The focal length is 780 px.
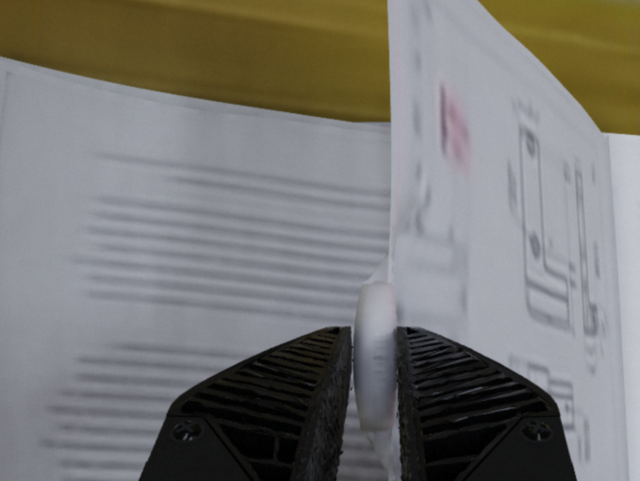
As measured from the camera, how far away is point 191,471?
0.404 feet

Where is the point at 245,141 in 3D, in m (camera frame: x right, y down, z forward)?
(-0.031, -0.042, 0.342)

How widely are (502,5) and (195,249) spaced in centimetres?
19.8

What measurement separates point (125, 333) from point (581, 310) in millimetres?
183

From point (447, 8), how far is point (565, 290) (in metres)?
0.122

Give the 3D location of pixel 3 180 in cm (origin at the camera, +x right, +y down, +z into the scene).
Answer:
(-12.2, -2.3, 32.1)

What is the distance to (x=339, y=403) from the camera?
158mm

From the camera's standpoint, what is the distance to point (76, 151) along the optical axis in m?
0.329

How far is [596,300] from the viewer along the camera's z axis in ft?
1.086

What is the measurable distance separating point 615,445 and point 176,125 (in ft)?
0.767

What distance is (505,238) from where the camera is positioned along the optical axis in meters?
0.257

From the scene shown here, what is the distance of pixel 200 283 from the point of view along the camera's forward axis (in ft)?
1.067

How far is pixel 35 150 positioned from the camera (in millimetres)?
326

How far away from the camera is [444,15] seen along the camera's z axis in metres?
0.239

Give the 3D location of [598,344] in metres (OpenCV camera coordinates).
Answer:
(0.121, 0.045, 0.328)

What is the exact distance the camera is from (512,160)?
0.887ft

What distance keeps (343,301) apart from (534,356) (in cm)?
9.4
